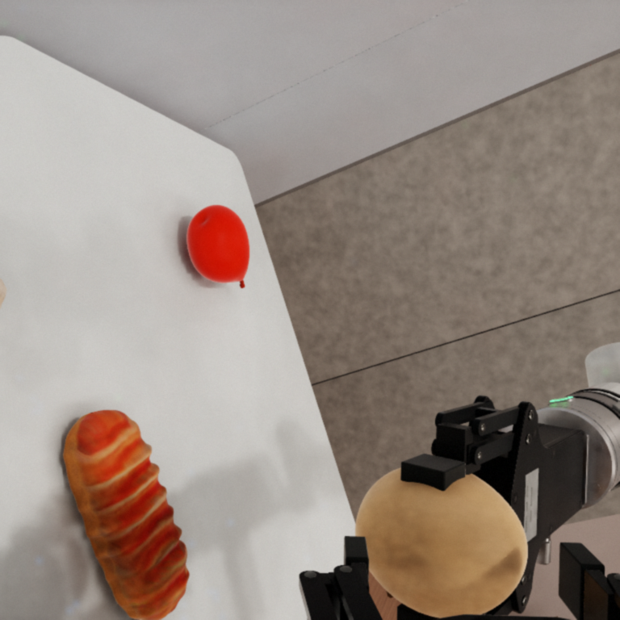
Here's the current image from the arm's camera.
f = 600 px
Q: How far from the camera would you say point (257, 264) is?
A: Depth: 822 millimetres.
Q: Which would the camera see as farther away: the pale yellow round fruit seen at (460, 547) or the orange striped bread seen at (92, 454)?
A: The orange striped bread is the more distant one.
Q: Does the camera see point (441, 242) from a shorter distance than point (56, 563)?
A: No
